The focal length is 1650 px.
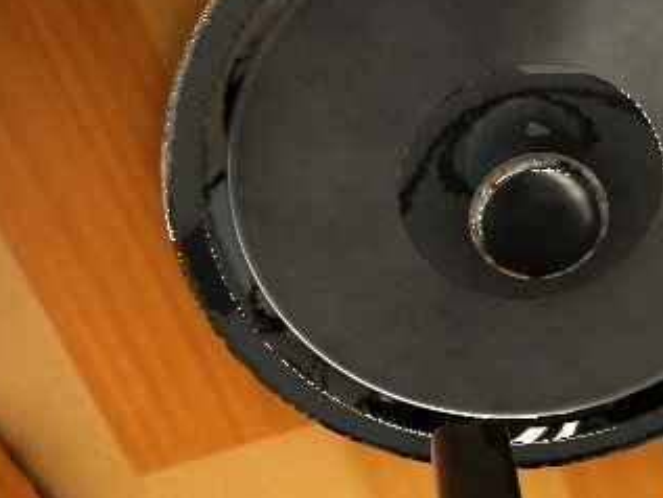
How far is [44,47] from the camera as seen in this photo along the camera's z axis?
21.4cm

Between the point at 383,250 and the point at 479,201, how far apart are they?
0.02 m

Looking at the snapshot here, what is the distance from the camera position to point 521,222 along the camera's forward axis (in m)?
0.21

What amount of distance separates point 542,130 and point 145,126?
5.3 centimetres

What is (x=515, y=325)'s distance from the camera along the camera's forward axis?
234 mm

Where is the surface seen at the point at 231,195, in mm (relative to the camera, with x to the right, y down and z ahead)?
(-14, -7, 225)

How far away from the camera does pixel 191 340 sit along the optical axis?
0.24 meters

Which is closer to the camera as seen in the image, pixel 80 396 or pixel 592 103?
pixel 592 103

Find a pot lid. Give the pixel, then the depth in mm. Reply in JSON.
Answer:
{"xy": [356, 114], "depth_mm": 217}

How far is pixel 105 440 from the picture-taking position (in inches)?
9.74

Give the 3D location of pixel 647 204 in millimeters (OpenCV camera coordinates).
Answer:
(43, -6, 223)

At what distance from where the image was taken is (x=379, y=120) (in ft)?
0.71

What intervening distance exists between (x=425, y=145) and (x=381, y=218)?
1.3cm

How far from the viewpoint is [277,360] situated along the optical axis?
0.24m

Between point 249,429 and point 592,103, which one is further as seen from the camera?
point 249,429

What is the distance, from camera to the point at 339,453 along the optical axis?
24.9 centimetres

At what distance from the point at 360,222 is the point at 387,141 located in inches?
0.52
